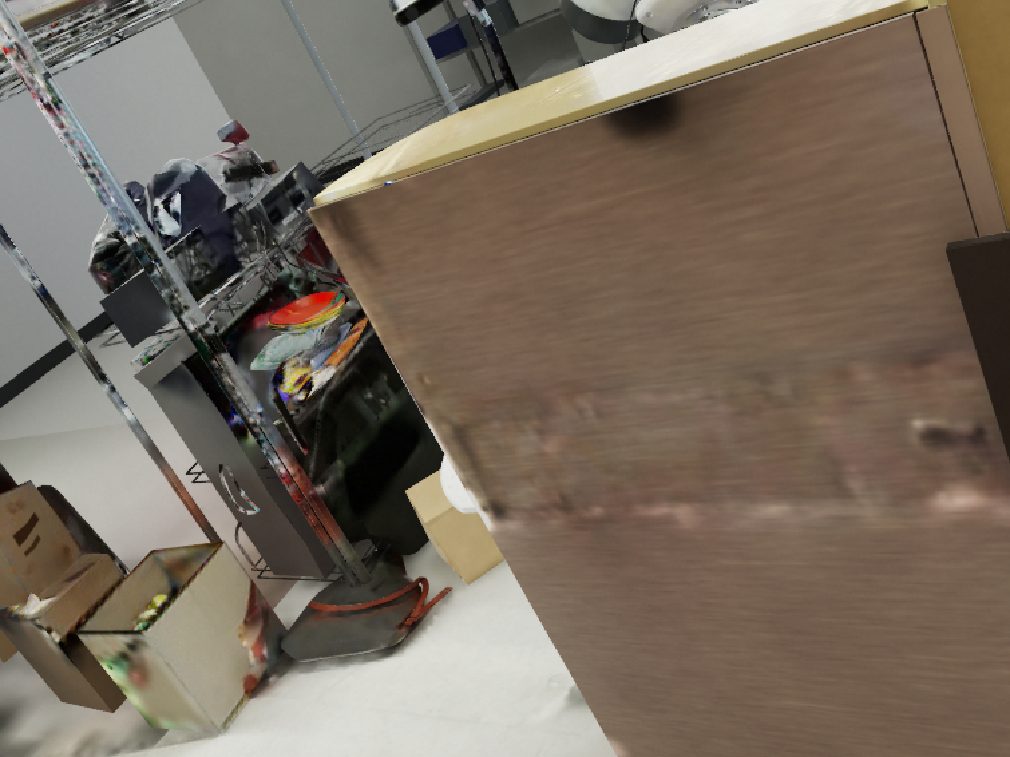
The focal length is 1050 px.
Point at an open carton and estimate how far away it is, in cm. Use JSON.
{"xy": [167, 668], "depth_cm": 209.0}
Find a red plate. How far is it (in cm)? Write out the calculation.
Pixel: (319, 302)
Endpoints: (269, 321), (345, 296)
Size in pixels = sqrt((345 - 269)^2 + (321 - 296)^2) = 80 px
Physical size ≈ 16.4 cm
Depth = focal length * physical size / size in pixels = 1050 * 16.4 / 80 = 215.2 cm
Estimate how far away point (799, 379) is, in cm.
92.4
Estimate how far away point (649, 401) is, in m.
1.028
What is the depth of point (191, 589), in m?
2.147
